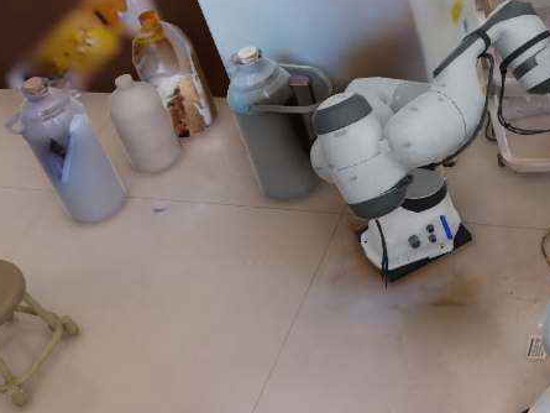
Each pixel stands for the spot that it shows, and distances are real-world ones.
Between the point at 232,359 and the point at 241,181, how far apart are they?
1.830ft

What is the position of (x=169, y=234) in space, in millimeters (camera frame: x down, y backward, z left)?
(66, -2353, 247)

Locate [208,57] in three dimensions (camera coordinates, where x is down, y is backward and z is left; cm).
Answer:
(-39.7, -262.4, 17.5)

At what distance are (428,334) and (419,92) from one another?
48.3 centimetres

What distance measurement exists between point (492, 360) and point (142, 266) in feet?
2.855

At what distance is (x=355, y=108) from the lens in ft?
5.119

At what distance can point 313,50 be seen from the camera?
7.240 ft

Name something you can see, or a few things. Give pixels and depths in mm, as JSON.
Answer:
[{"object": "pale blue vacuum flask", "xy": [71, 170], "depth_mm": 2343}]

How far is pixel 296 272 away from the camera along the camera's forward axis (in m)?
2.147

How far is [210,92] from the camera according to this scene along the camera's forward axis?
2.625 m

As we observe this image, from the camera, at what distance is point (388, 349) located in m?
1.922

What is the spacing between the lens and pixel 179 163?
2.544 metres

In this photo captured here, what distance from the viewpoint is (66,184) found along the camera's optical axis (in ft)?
7.788

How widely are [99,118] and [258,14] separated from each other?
77.4cm

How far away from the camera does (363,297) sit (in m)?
2.040
